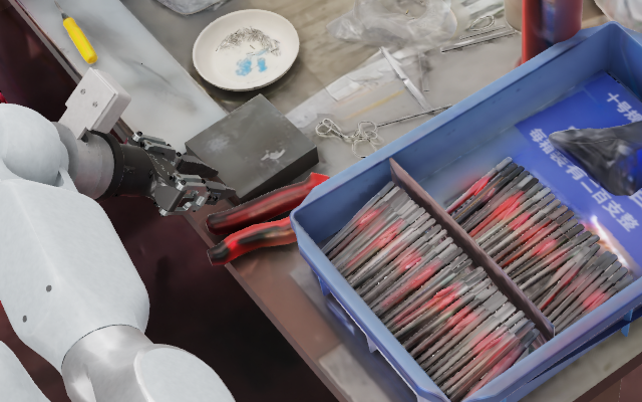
The nearer to the camera, of the white plate and the thin metal strip at [575, 286], is the thin metal strip.
